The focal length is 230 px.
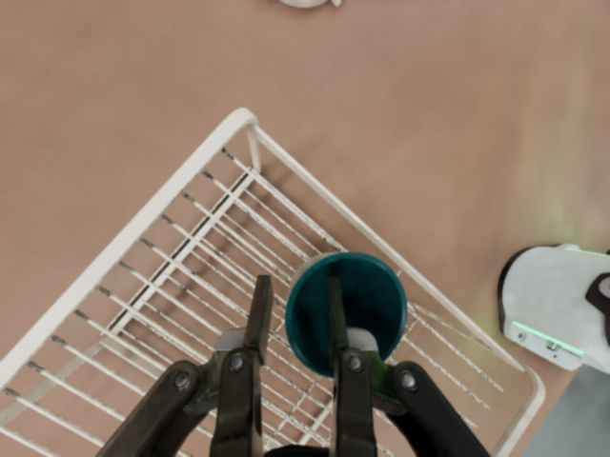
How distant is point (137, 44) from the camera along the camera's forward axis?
0.892 feet

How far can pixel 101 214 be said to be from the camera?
271mm

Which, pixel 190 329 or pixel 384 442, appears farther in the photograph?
pixel 384 442

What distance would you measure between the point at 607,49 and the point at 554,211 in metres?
0.300

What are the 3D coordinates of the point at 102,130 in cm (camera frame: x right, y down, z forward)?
(-23.6, -11.4, 26.8)

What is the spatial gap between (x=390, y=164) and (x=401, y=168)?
19mm

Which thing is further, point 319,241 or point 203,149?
point 319,241

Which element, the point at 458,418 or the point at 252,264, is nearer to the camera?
the point at 458,418

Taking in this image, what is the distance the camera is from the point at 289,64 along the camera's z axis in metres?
0.305

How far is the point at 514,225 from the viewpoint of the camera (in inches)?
14.77

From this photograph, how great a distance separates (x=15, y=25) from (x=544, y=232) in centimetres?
76.4

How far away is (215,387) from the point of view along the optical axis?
85 mm

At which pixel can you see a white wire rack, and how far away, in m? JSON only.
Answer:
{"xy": [65, 308], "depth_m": 0.115}

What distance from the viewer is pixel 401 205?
1.116 ft

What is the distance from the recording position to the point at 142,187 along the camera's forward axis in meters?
0.278

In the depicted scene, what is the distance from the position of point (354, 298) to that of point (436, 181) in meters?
0.277

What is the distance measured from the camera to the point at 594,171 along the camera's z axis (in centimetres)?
40.1

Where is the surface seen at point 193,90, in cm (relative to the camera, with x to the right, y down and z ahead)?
(-13.8, -17.0, 28.4)
